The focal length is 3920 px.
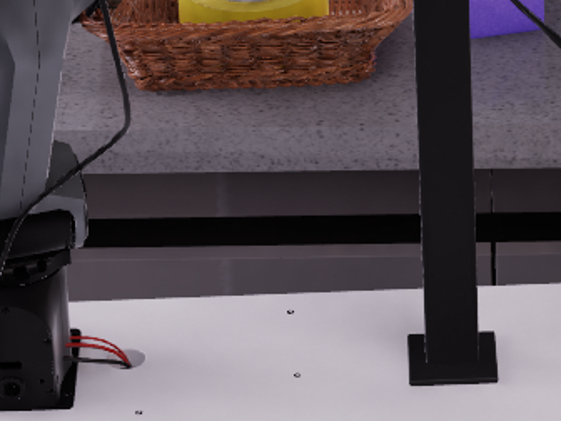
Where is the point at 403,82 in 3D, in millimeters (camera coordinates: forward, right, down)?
(2831, 89, -92)

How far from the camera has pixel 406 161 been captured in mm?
2792

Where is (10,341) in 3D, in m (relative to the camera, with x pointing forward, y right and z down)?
(2.600, -0.179, 0.087)

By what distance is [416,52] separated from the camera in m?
2.522

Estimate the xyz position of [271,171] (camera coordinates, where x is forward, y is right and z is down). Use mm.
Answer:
(2802, -7, -28)

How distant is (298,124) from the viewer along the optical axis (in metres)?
2.786

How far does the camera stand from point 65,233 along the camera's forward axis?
2597mm

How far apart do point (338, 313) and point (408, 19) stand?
11.68 inches

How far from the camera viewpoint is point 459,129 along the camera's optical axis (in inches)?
100.39

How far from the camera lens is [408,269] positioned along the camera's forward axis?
2.871 metres

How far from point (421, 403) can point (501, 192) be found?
0.269 metres

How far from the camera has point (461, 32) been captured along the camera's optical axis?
2513mm

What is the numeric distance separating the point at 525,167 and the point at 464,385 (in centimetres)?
22.2

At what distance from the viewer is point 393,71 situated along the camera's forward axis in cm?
284.6

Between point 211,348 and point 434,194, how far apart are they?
212 millimetres

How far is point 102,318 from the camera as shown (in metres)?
2.724
